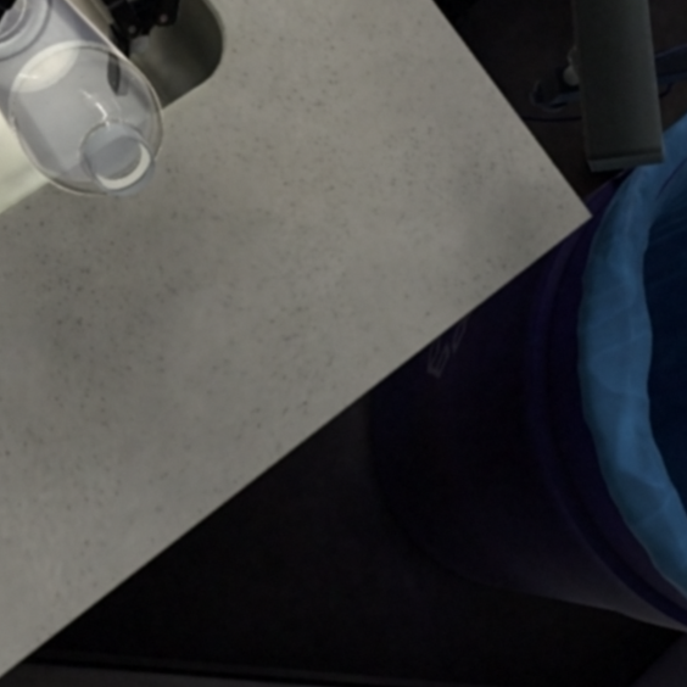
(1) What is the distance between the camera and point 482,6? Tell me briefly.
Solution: The camera sees point 482,6 at a depth of 1.95 m.
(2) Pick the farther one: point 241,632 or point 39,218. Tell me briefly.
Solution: Of point 241,632 and point 39,218, the one with the larger depth is point 241,632.
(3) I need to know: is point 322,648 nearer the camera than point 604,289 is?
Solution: no
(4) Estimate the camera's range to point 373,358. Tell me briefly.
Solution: Point 373,358 has a depth from the camera of 0.92 m.
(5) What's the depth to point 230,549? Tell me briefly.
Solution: The estimated depth of point 230,549 from the camera is 1.74 m.
